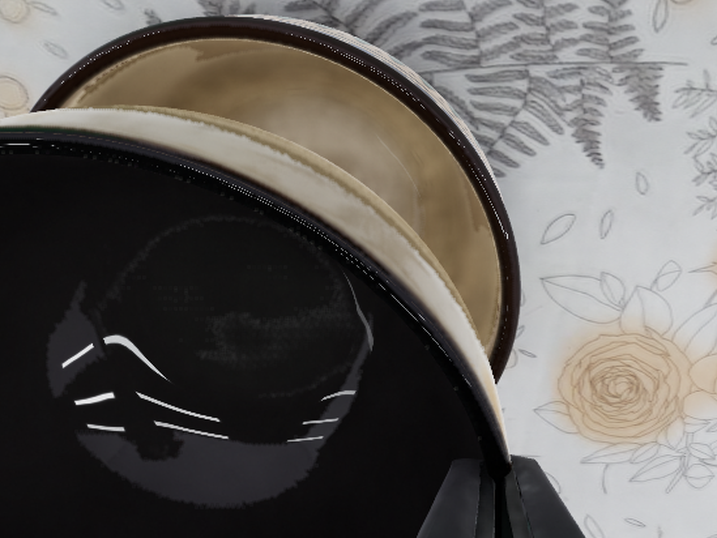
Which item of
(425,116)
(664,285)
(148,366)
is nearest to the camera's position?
(425,116)

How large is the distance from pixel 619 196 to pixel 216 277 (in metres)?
0.11

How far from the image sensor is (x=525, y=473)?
11.1cm

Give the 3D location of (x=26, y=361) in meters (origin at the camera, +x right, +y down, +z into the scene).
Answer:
(-0.063, 0.017, 0.173)

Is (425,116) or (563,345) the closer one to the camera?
(425,116)

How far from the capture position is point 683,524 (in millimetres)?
268

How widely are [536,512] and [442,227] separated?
0.13 m

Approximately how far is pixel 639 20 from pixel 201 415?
0.460 feet

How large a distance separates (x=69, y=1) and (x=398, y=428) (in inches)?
5.68

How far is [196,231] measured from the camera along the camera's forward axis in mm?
166

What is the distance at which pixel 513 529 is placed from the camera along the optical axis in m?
0.10

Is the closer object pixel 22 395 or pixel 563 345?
pixel 22 395

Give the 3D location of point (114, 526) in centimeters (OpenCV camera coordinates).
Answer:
(-4.8, 5.1, 17.9)

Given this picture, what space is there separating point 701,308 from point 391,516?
0.12 m

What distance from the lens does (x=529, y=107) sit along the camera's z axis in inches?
8.45

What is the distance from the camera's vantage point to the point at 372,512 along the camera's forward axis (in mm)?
169

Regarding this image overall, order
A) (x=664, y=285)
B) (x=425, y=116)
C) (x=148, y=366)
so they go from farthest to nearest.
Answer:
(x=664, y=285) > (x=148, y=366) > (x=425, y=116)

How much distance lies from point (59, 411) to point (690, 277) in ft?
0.54

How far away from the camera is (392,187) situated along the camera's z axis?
0.737 ft

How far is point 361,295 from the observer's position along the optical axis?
166mm

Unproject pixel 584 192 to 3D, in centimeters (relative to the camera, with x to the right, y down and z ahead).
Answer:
(6.2, -2.1, 22.2)

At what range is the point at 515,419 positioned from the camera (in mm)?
261
